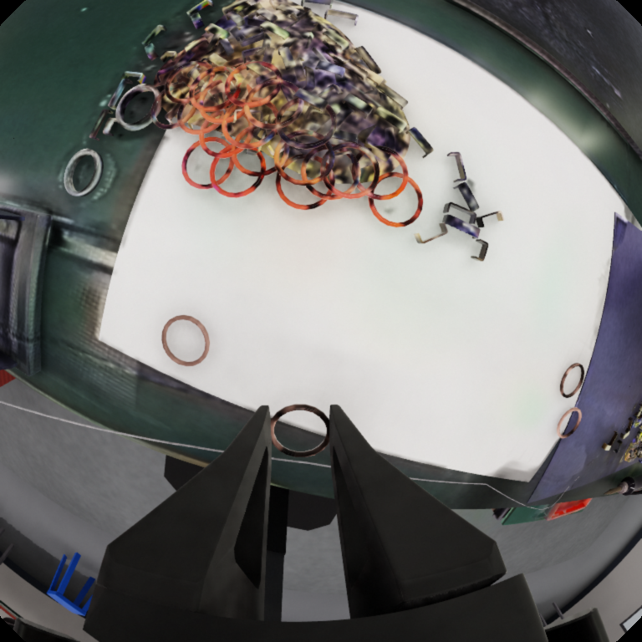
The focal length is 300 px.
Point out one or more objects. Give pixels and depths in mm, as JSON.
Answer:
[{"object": "small metal ring", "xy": [307, 407], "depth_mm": 104}, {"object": "orange-red ring", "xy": [391, 223], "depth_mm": 116}, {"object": "pale grey ring", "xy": [120, 115], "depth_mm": 98}]

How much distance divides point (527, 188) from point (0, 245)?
0.291 metres

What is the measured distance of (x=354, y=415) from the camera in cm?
14.0

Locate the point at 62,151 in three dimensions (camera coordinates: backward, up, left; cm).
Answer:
(-10.1, 9.2, 14.0)

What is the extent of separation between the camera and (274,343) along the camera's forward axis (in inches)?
5.11

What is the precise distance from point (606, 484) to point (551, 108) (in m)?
0.356

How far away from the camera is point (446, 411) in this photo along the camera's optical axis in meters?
0.142

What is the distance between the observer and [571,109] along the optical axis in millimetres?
106

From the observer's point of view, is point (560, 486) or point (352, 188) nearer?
point (352, 188)

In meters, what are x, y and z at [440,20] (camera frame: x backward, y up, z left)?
(-0.094, 0.163, -0.065)

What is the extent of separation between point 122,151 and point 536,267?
0.705ft

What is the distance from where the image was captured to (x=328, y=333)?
0.426ft

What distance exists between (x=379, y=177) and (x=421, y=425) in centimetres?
12.0

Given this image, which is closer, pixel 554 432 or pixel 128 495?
pixel 554 432

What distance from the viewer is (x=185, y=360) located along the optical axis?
13.0 centimetres

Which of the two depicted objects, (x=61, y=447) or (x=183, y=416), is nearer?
(x=183, y=416)

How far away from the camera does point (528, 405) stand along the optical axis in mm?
146

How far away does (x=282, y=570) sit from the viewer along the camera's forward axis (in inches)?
17.25
